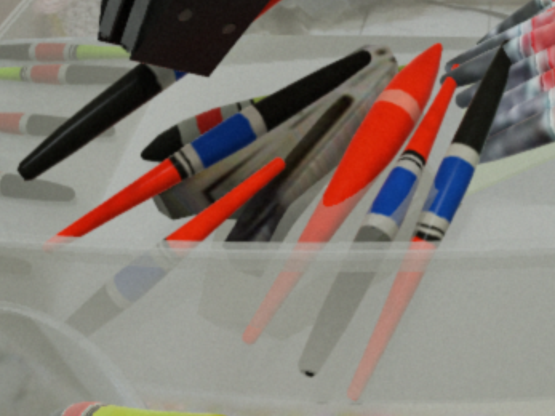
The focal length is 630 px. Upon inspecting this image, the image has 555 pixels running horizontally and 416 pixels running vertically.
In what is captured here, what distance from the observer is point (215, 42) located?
0.505 ft

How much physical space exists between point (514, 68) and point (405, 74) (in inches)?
1.34

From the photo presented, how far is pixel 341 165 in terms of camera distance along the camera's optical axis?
178 millimetres

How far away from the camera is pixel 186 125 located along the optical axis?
0.728 ft

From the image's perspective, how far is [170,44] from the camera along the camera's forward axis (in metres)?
0.147

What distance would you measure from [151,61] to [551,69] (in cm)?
11.1

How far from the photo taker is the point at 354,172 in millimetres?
174

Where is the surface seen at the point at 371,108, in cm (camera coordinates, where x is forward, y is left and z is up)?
(18.8, -2.8, 3.0)

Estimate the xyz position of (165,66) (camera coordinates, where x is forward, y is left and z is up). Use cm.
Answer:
(15.3, 2.8, 3.4)

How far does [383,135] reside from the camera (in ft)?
0.587

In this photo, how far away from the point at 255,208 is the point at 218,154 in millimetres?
22

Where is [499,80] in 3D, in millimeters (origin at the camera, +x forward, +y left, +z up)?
(176, -66, 37)

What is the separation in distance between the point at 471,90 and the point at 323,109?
4.7cm

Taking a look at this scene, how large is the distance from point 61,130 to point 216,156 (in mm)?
49

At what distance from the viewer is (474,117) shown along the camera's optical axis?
17.3 centimetres

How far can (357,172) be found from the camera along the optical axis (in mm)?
174

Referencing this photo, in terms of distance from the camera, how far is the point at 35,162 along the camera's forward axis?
0.483 feet

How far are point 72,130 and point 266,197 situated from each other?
0.055 meters

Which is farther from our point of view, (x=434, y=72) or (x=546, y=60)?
(x=434, y=72)
